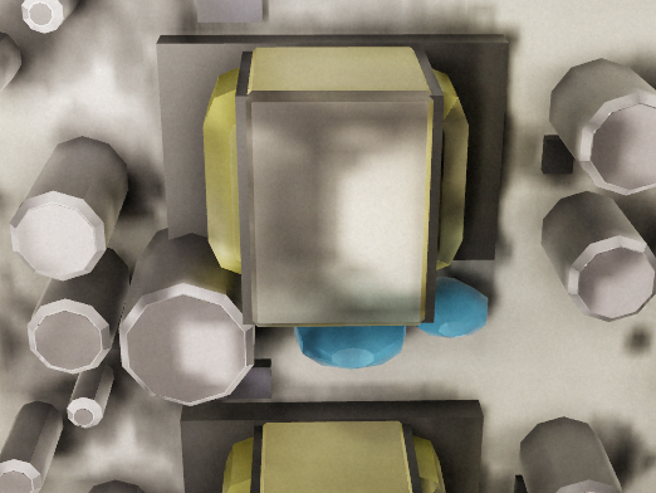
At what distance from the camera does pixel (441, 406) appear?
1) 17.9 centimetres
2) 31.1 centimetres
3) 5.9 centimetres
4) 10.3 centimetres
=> 4)
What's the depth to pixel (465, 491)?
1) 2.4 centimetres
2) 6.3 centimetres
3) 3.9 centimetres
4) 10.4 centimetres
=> 4)
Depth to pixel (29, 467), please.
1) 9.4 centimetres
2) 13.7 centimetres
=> 1)
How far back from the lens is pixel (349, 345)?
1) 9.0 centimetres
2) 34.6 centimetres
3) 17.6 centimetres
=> 1)
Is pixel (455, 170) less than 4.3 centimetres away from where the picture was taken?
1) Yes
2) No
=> 2)
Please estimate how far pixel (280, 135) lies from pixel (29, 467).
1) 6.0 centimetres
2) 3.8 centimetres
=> 2)
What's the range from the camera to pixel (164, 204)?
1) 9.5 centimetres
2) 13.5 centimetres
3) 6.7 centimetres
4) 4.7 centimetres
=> 1)
